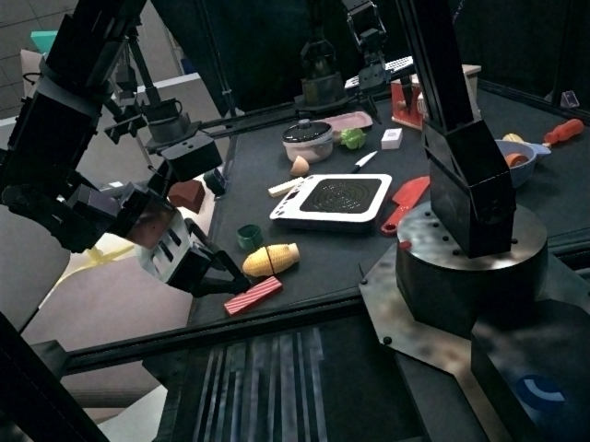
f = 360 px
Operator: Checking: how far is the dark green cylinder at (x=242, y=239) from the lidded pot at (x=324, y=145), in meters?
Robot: Roughly 0.323 m
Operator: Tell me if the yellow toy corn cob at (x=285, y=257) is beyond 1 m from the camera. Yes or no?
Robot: No
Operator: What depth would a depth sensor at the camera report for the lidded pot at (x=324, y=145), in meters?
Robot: Roughly 0.785 m
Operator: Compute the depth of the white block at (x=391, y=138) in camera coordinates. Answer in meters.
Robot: Roughly 0.796 m
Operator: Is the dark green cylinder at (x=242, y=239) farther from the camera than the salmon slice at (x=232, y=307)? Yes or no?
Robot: Yes
